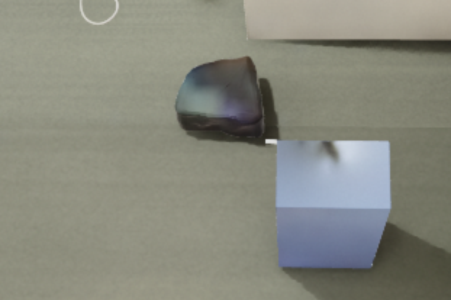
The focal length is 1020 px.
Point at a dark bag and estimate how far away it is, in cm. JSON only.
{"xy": [234, 105], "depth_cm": 271.5}
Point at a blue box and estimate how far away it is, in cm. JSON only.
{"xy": [327, 180], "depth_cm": 218.5}
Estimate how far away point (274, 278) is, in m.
2.695
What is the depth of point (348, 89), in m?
2.876
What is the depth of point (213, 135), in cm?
284.5
